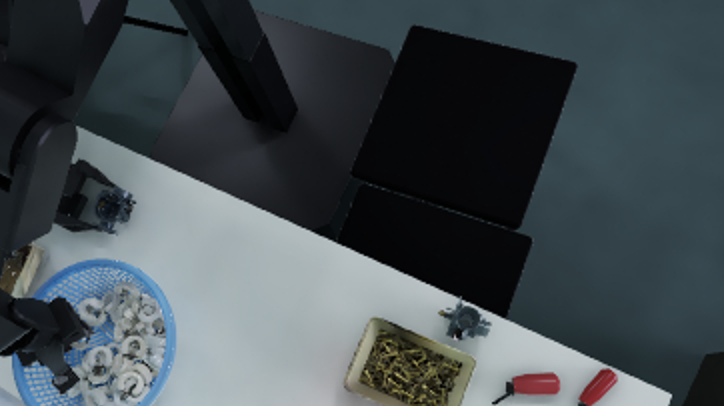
Input: Which is closer to where the photo was taken from, the point at [469, 245] or the grey carburetor at [455, 327]?
Output: the grey carburetor at [455, 327]
Input: The black stool at [507, 113] to the grey carburetor at [455, 327], how far?
Output: 0.69 metres
Input: Distance of the point at [241, 185] from the lens?
Output: 1.52 metres
Input: Which is further into the scene, the point at [43, 327] or the black stool at [507, 113]?
Output: the black stool at [507, 113]
Input: what depth is the point at [355, 99] at
Output: 1.57 metres
Input: What's the camera's distance to the point at [457, 107]?
Output: 1.35 metres
Input: distance from camera to the point at [411, 181]?
Output: 1.30 metres
